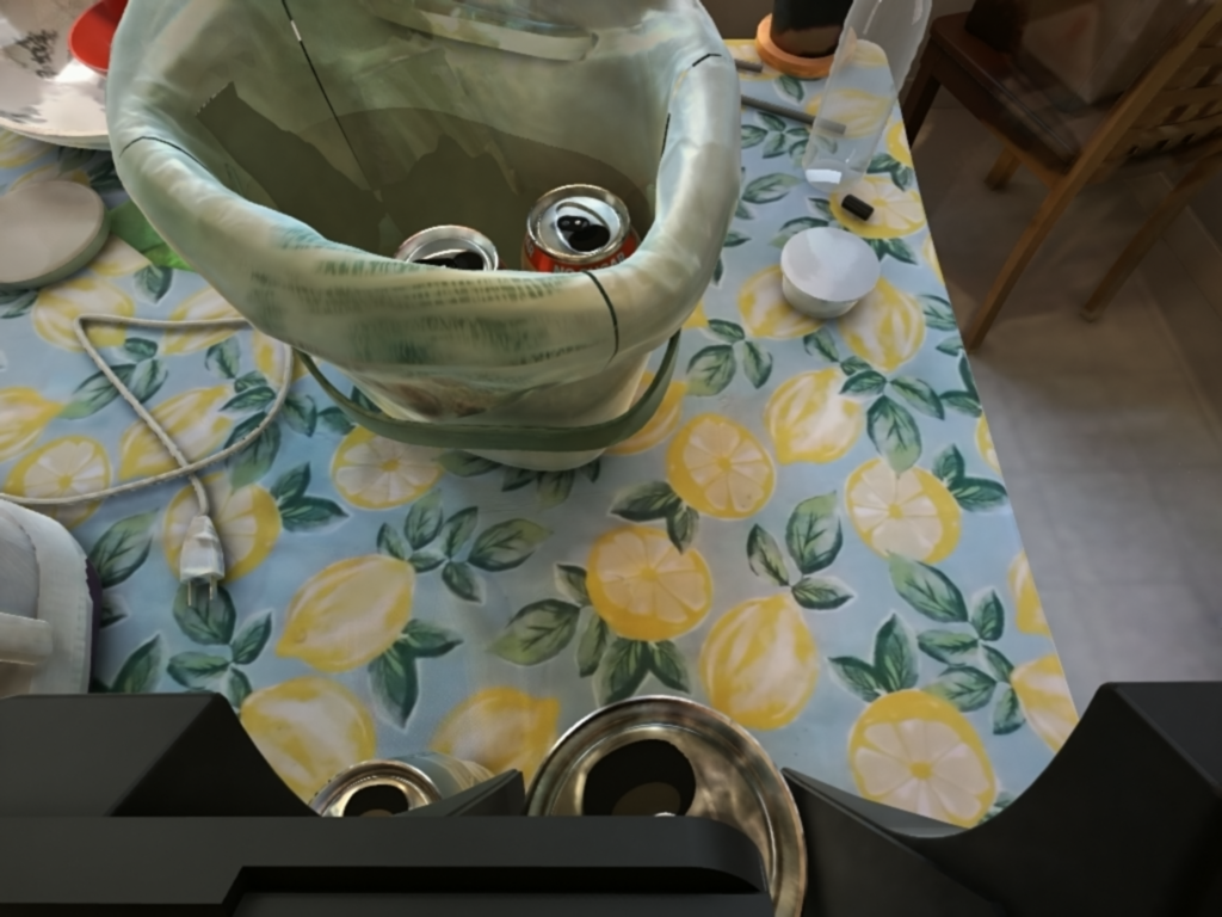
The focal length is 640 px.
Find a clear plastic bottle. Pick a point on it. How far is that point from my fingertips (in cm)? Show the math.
Where the fingertips would meet: pixel (645, 784), depth ≈ 14.8 cm
Clear plastic bottle: pixel (863, 109), depth ≈ 48.6 cm
Ahead = object depth - fingertip depth = 48.6 - 14.8 = 33.8 cm
Right of the fingertips ≈ 18.3 cm
Down from the fingertips ≈ -34.0 cm
Distance = sqrt(ahead^2 + right^2 + down^2) = sqrt(33.8^2 + 18.3^2 + (-34.0)^2) = 51.3 cm
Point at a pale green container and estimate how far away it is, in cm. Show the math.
Location: (433, 334)
Opposite edges: (142, 211), (734, 211)
Size in pixels = 734 - 142 = 592 px
Real size ≈ 25.8 cm
Depth = focal length * real size / size in pixels = 640 * 25.8 / 592 = 27.9 cm
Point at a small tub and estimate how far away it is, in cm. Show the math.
Location: (845, 263)
Opposite edges: (782, 272), (879, 272)
Size in pixels = 879 - 782 = 97 px
Real size ≈ 7.3 cm
Depth = focal length * real size / size in pixels = 640 * 7.3 / 97 = 48.2 cm
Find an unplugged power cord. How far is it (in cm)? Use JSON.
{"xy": [207, 554], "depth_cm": 39.9}
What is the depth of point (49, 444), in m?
0.45
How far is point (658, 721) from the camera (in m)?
0.13
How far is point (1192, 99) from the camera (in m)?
0.95
